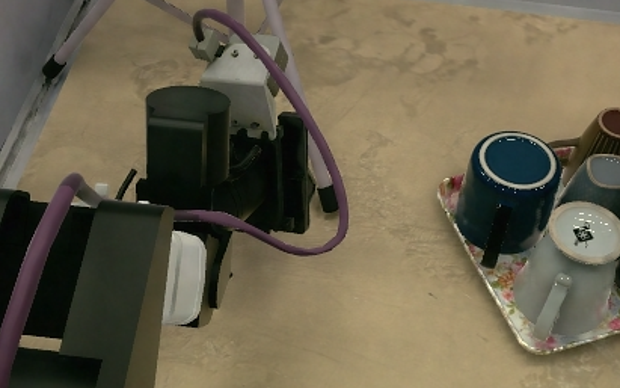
Seen from the camera, the blue mug near (519, 194) lies at a depth of 81.3 cm.
The camera sees point (175, 280) at a depth of 49.6 cm.
In the depth comparison of the patterned tray near (450, 187) and point (586, 11), the closer one is the patterned tray near (450, 187).
Point (555, 30) sits 110.3 cm from the camera.
